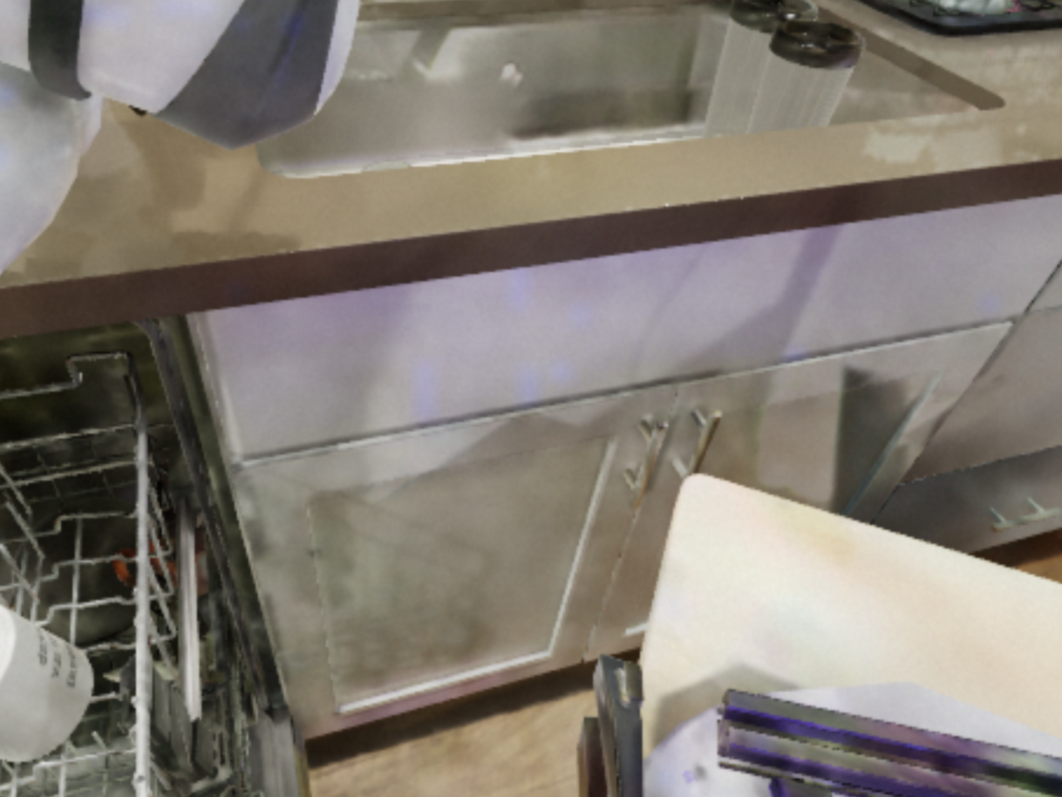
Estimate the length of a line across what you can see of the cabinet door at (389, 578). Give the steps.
Actual span ~ 41.7 cm
Endpoints: (262, 601), (625, 536)
Span in the image = sqrt((625 - 262)**2 + (601 - 536)**2) = 369 px
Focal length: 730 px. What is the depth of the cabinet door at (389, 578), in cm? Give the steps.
Distance = focal length * actual span / span in the image = 730 * 41.7 / 369 = 82.5 cm
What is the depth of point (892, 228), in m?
0.643
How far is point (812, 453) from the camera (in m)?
0.882
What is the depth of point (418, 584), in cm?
82.3
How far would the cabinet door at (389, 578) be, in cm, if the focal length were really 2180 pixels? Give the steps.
Distance = focal length * actual span / span in the image = 2180 * 41.7 / 369 = 246.4 cm
